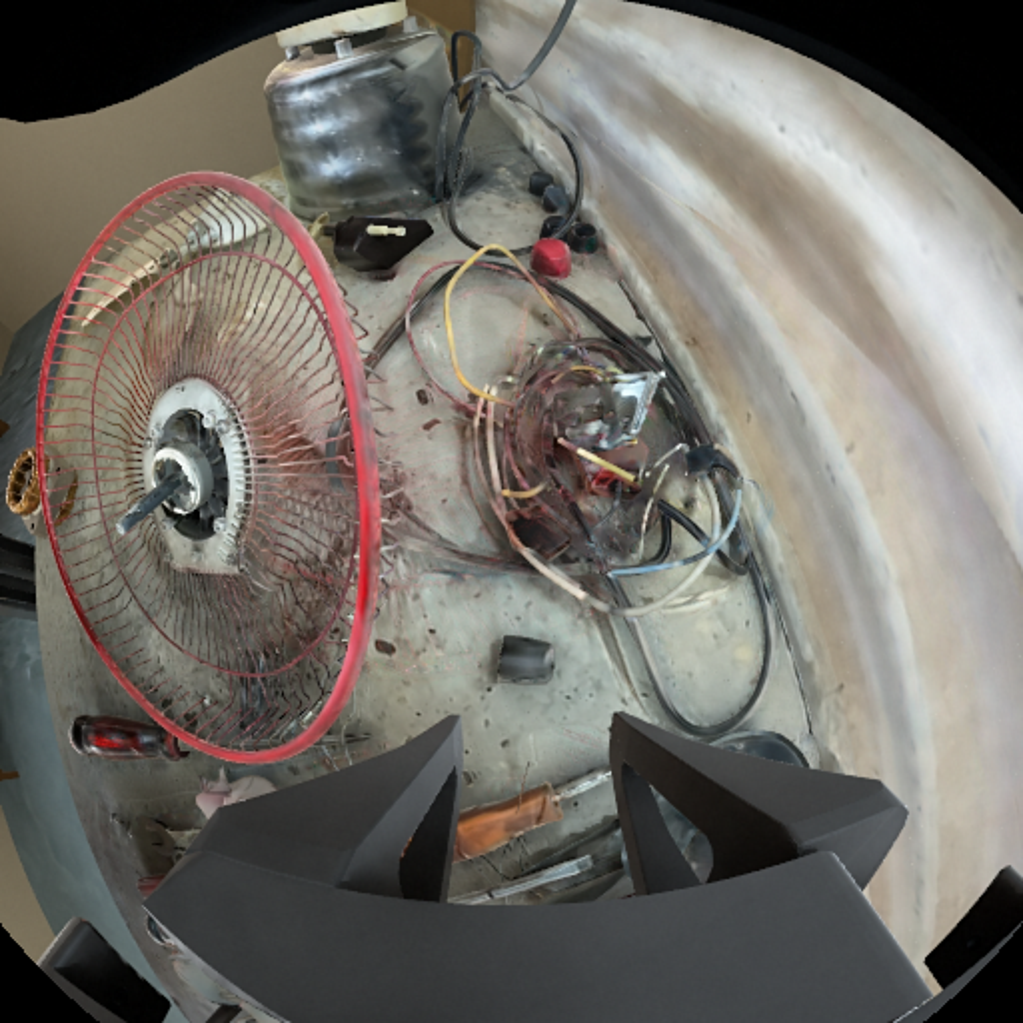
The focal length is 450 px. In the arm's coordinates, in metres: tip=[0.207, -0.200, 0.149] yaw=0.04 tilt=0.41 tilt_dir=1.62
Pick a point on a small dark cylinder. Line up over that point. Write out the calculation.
Small dark cylinder: pixel (518, 658)
Spot straight below the gripper: (525, 687)
Offset right in the image ≈ -0.003 m
Offset up in the image ≈ 0.016 m
Image right, in the arm's axes = (cos(yaw), sin(yaw)) = (cos(0.04), sin(0.04)) = (0.999, 0.040)
Image up, in the arm's axes = (-sin(yaw), cos(yaw)) = (-0.040, 0.999)
Move = offset right × image right + offset up × image up = -0.003 × (0.999, 0.040) + 0.016 × (-0.040, 0.999) = (-0.004, 0.016) m
Target = tip + move = (0.207, -0.200) + (-0.004, 0.016) = (0.203, -0.184) m
Length of the move = √((-0.004)² + 0.016²) = 0.016 m
Lined up before moving (within 0.02 m)? 0.016 < 0.02, so yes
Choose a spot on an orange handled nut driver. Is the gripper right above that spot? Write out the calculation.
Orange handled nut driver: pixel (536, 812)
Spot straight below the gripper: (525, 687)
Offset right in the image ≈ 0.006 m
Offset up in the image ≈ -0.062 m
Image right, in the arm's axes = (cos(yaw), sin(yaw)) = (cos(0.04), sin(0.04)) = (0.999, 0.040)
Image up, in the arm's axes = (-sin(yaw), cos(yaw)) = (-0.040, 0.999)
Move = offset right × image right + offset up × image up = 0.006 × (0.999, 0.040) + (-0.062) × (-0.040, 0.999) = (0.008, -0.062) m
Target = tip + move = (0.207, -0.200) + (0.008, -0.062) = (0.215, -0.262) m
Length of the move = √(0.008² + (-0.062)²) = 0.063 m
Lined up (within 0.02 m)? 0.063 ≥ 0.02, so no
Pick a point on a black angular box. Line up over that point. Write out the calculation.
Black angular box: pixel (364, 250)
Spot straight below the gripper: (525, 687)
Offset right in the image ≈ -0.106 m
Offset up in the image ≈ 0.261 m
Image right, in the arm's axes = (cos(yaw), sin(yaw)) = (cos(0.04), sin(0.04)) = (0.999, 0.040)
Image up, in the arm's axes = (-sin(yaw), cos(yaw)) = (-0.040, 0.999)
Move = offset right × image right + offset up × image up = -0.106 × (0.999, 0.040) + 0.261 × (-0.040, 0.999) = (-0.116, 0.256) m
Target = tip + move = (0.207, -0.200) + (-0.116, 0.256) = (0.091, 0.056) m
Length of the move = √((-0.116)² + 0.256²) = 0.281 m
Lined up before moving (within 0.02 m)? 0.281 ≥ 0.02, so no
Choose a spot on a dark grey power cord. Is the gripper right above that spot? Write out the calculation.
Dark grey power cord: pixel (478, 82)
Spot straight below the gripper: (525, 687)
Offset right in the image ≈ -0.033 m
Offset up in the image ≈ 0.396 m
Image right, in the arm's axes = (cos(yaw), sin(yaw)) = (cos(0.04), sin(0.04)) = (0.999, 0.040)
Image up, in the arm's axes = (-sin(yaw), cos(yaw)) = (-0.040, 0.999)
Move = offset right × image right + offset up × image up = -0.033 × (0.999, 0.040) + 0.396 × (-0.040, 0.999) = (-0.049, 0.394) m
Target = tip + move = (0.207, -0.200) + (-0.049, 0.394) = (0.158, 0.194) m
Length of the move = √((-0.049)² + 0.394²) = 0.397 m
Lined up (within 0.02 m)? 0.397 ≥ 0.02, so no
